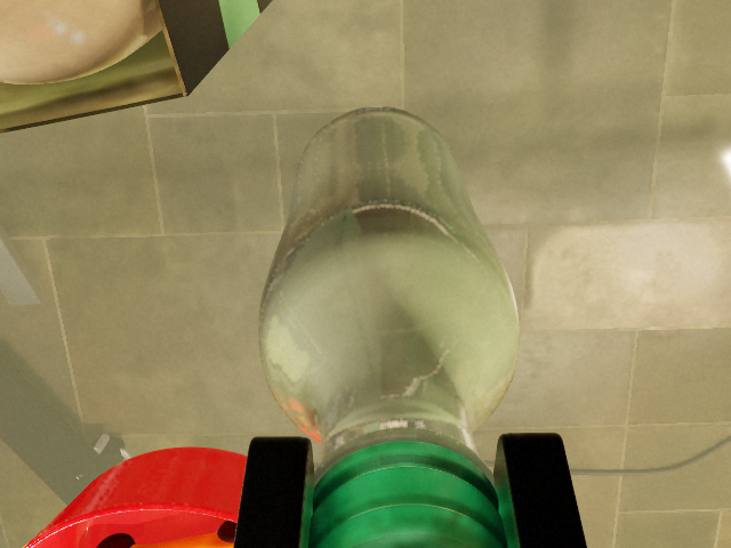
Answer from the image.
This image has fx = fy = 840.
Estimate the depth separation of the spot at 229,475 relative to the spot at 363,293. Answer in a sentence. Behind the spot at 363,293, at a greater camera distance, sits the spot at 229,475, by 0.124 m.
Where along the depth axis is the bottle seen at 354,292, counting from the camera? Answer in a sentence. Relative to the camera, the bottle seen at 354,292 sits at a depth of 0.134 m.
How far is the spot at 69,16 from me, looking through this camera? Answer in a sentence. The range from the camera to the spot at 69,16 is 0.115 m.
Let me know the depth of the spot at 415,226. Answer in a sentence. Relative to the camera, the spot at 415,226 sits at a depth of 0.142 m.
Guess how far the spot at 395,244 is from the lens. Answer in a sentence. Measured from the camera, the spot at 395,244 is 0.139 m away.
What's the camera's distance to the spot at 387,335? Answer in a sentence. The depth of the spot at 387,335 is 0.128 m.
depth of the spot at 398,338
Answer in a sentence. The estimated depth of the spot at 398,338 from the camera is 0.127 m.
